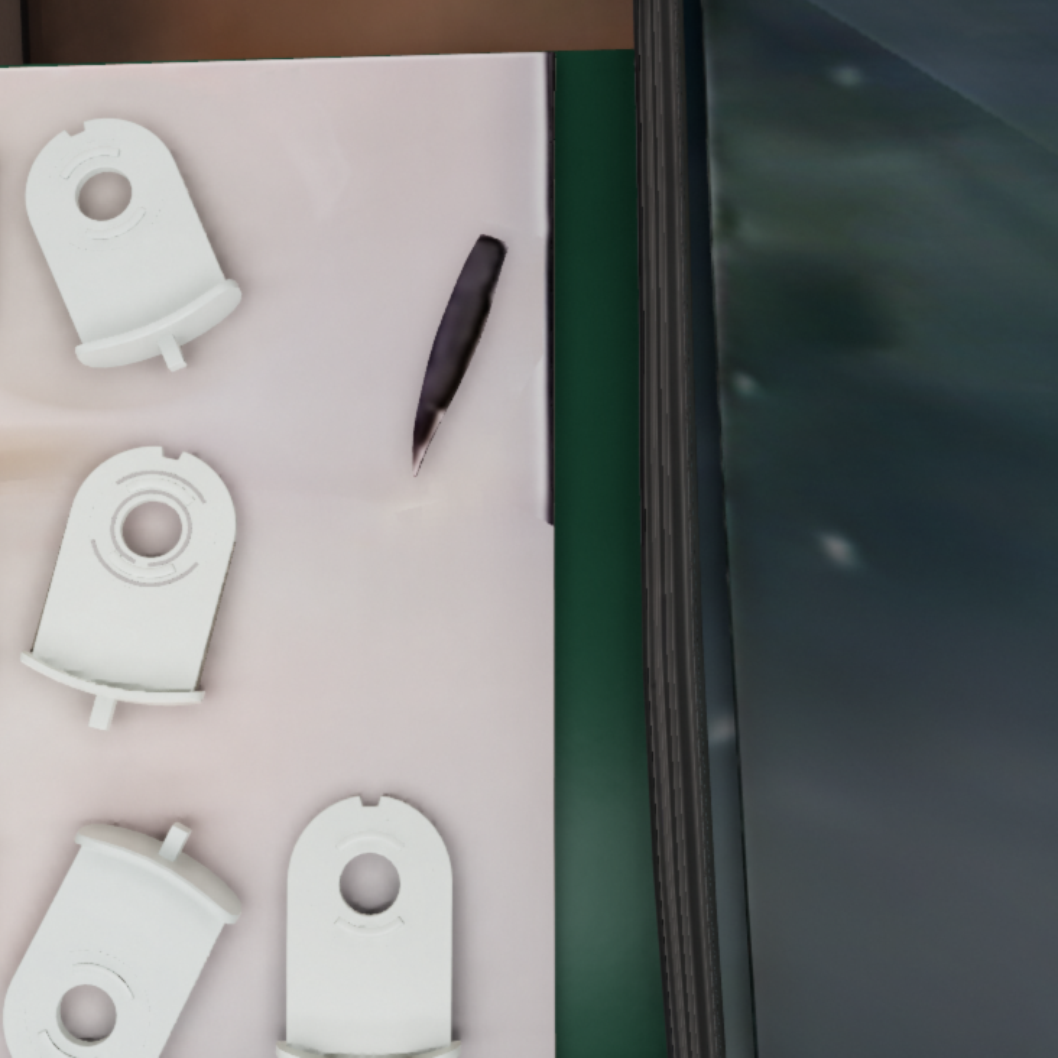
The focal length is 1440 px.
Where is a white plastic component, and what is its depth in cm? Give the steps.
Location: (101, 639)
Edge pixels: (101, 729), (159, 446)
Apparent size = sqrt((159 - 101)**2 + (729 - 446)**2) = 289 px
True size ~ 9.7 cm
Depth = focal length * true size / apparent size = 1440 * 9.7 / 289 = 48.3 cm
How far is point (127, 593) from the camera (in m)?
0.48
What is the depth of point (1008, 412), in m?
0.34
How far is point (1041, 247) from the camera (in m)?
0.34
